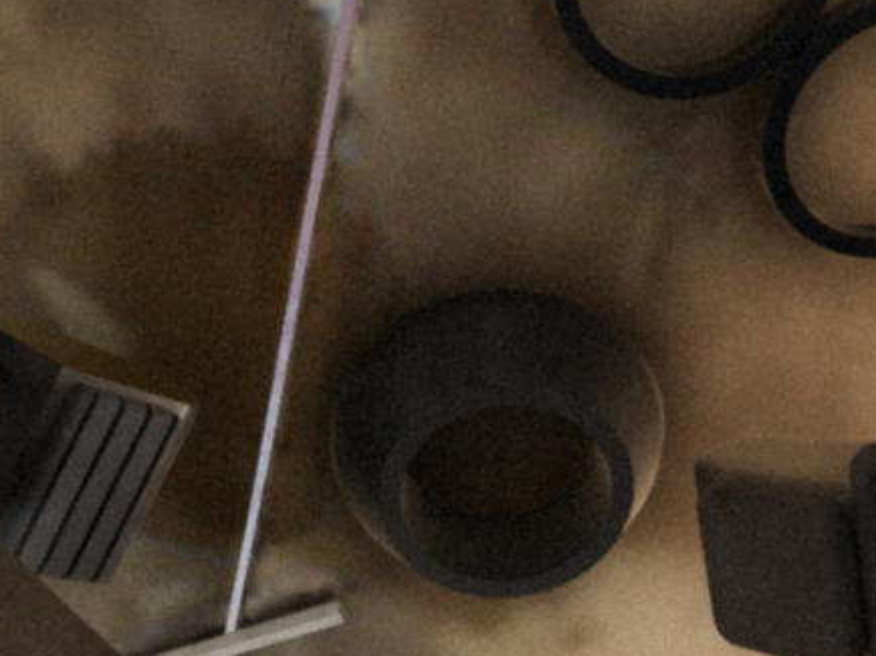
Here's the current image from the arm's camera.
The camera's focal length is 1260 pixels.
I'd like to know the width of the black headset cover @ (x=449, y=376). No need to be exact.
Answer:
approx. 4 centimeters
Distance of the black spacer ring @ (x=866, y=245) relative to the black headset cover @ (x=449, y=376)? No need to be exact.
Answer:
approx. 6 centimeters
